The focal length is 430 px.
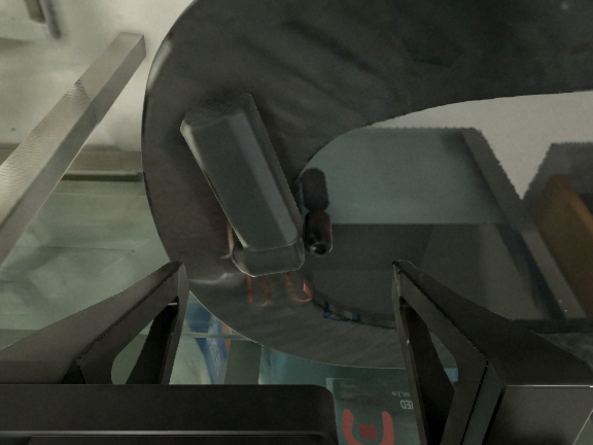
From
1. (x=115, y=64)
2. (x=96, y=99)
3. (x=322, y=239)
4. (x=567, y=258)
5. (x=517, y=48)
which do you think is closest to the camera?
(x=517, y=48)

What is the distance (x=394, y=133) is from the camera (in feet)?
0.912

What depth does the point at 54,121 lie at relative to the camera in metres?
0.452

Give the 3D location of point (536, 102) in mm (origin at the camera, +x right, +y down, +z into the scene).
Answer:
(146, -73, 262)

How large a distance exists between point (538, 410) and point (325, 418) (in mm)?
41

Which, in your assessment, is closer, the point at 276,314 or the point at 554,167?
the point at 554,167

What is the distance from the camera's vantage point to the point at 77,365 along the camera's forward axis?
8.2cm

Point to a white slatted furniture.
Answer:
[9, 203]

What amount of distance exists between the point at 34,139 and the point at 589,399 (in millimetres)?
478

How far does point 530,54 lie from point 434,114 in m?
0.059

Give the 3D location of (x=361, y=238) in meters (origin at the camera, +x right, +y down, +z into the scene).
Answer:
(0.052, 0.013, 0.343)

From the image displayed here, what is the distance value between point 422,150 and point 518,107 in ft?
0.201

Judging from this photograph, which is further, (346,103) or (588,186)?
(588,186)

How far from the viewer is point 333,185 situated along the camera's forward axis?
12.13 inches

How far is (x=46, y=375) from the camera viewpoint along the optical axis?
78 millimetres

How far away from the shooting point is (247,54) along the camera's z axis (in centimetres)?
23.8

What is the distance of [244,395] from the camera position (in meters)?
0.072

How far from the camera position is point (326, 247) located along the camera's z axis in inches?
11.64
